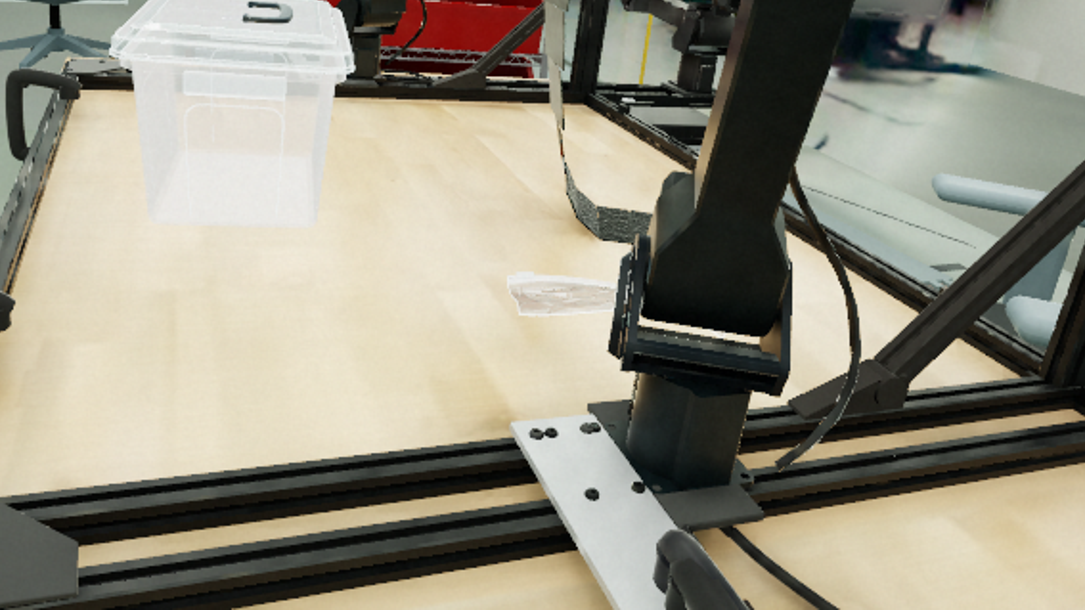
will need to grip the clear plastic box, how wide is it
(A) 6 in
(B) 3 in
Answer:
(A)
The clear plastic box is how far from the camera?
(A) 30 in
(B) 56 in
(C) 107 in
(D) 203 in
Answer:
(A)
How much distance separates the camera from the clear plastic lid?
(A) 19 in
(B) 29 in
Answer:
(B)
